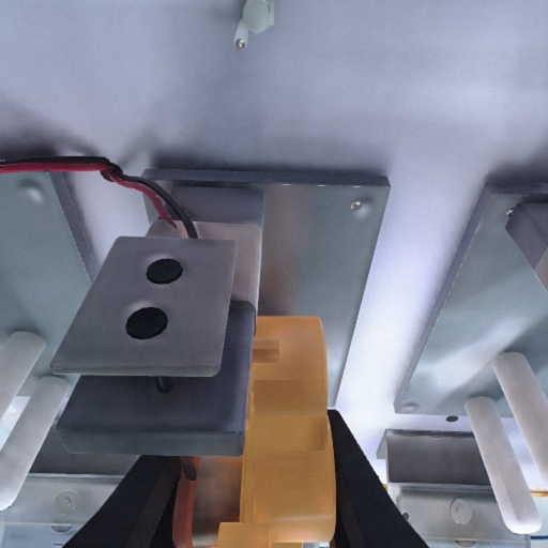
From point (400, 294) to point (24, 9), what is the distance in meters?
0.139

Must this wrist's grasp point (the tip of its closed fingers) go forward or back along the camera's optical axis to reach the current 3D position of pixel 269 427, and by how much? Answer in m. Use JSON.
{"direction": "back", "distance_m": 0.021}

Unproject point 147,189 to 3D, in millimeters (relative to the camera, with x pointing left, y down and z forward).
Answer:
(33, -22, 103)

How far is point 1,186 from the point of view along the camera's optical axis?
4.49 inches

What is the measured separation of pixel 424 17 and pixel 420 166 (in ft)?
0.123

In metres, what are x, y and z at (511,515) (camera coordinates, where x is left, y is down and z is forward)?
(-0.087, 0.088, 0.146)

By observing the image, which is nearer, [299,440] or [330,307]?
[299,440]

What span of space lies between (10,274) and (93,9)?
9.1 cm

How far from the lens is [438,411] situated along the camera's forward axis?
7.45 inches

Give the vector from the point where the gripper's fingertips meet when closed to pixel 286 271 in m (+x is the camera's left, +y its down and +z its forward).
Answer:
(-0.008, -0.040, 0.031)

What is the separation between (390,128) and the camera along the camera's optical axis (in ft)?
0.356

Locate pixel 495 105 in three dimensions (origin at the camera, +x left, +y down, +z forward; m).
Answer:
(-0.057, -0.044, 0.103)

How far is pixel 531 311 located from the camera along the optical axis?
0.468 ft

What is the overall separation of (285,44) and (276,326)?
0.221ft

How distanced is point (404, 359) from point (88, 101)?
0.501ft

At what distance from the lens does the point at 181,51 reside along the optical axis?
0.098 metres

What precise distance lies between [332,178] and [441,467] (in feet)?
0.581

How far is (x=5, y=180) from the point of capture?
0.370 feet

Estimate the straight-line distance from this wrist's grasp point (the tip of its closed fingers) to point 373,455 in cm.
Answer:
16.5

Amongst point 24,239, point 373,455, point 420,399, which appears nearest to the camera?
point 24,239

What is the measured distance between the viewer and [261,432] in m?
0.083

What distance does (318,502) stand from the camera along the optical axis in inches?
3.13

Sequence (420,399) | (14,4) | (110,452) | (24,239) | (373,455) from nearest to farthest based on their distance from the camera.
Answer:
1. (110,452)
2. (14,4)
3. (24,239)
4. (420,399)
5. (373,455)

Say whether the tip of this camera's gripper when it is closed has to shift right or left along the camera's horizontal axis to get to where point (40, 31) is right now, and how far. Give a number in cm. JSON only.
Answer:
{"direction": "left", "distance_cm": 5.2}

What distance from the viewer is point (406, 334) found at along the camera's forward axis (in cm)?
16.5

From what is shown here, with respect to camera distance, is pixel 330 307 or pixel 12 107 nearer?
pixel 12 107

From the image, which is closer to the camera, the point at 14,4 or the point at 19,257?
the point at 14,4
